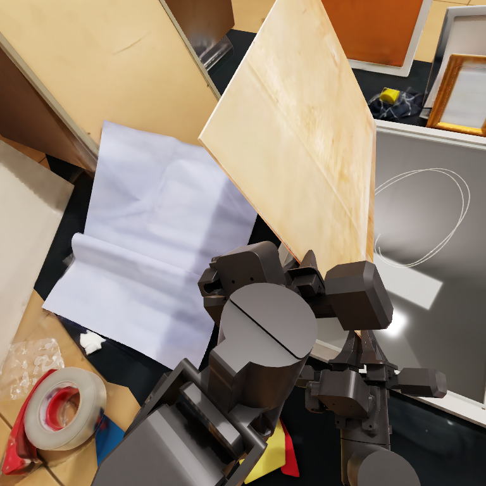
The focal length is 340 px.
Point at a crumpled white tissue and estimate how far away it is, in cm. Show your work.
Position in the image: (89, 338)
Opposite edges: (82, 346), (98, 336)
Apparent size = √((98 − 82)² + (346 − 336)²) = 19 px
Actual size ≈ 3.8 cm
Depth = focal length × actual size ÷ apparent size = 340 × 3.8 ÷ 19 = 68.0 cm
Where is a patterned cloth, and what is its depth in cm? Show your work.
Position in the image: (385, 107)
Opposite edges: (389, 88), (393, 118)
Apparent size = √((393 − 389)² + (118 − 88)²) = 30 px
Actual size ≈ 7.6 cm
Depth = focal length × actual size ÷ apparent size = 340 × 7.6 ÷ 30 = 86.1 cm
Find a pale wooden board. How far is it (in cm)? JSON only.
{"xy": [288, 167], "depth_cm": 40.1}
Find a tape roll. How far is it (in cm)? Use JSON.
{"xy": [50, 394], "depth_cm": 60.6}
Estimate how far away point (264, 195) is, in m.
0.343
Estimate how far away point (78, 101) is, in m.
0.697
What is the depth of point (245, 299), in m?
0.210
